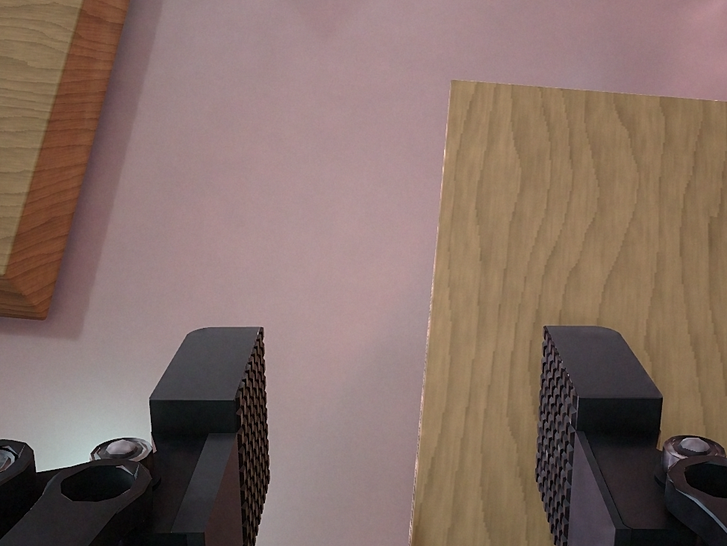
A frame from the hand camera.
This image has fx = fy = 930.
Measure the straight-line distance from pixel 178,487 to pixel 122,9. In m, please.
The distance is about 0.290m.
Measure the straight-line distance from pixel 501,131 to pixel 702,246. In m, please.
The distance is about 0.039m.
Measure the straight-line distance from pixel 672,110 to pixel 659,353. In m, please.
The distance is about 0.046m.
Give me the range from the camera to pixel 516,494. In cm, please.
That's 13.6cm.
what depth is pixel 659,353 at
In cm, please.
14.5cm, roughly.
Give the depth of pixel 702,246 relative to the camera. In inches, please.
Looks like 6.0in.
